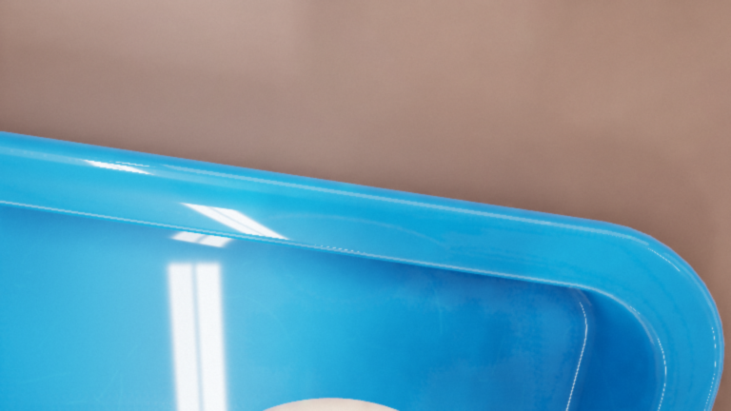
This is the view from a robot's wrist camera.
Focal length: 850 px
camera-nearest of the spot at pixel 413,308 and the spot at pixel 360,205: spot at pixel 360,205
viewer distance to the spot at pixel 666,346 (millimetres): 225
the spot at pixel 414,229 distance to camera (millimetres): 214
